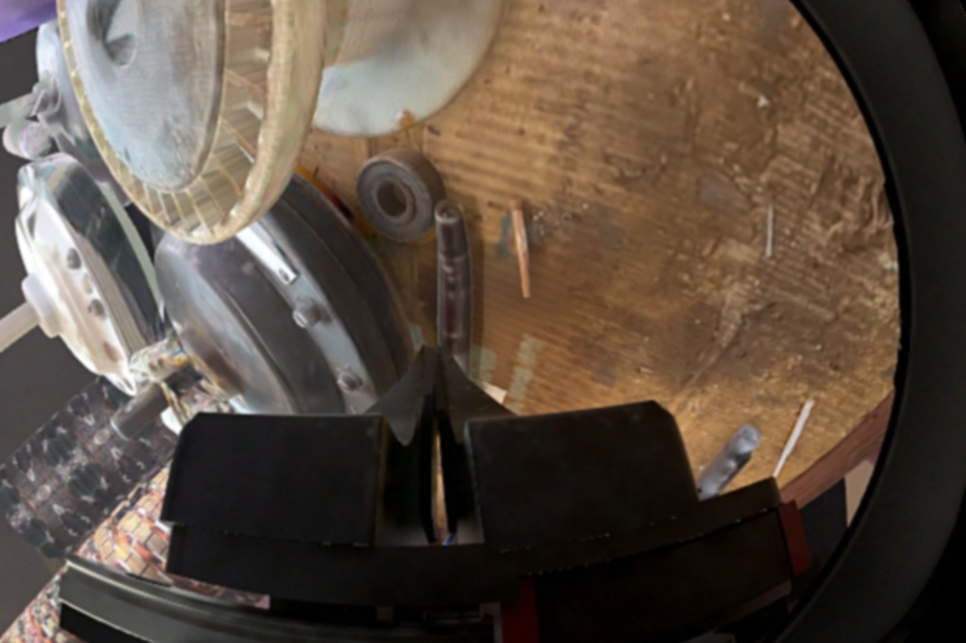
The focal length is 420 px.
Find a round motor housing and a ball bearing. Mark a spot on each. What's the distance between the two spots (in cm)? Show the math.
Round motor housing: at (102, 282), depth ≈ 15.9 cm
Ball bearing: at (396, 214), depth ≈ 16.2 cm
Gap across the image ≈ 14.9 cm
Depth gap = 16.2 − 15.9 = 0.3 cm
Distance = √(gap across the image² + depth gap²) = √(14.9² + 0.3²) = 14.9 cm
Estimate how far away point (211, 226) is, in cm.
8.8
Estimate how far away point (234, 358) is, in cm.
16.9
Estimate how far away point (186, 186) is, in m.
0.083
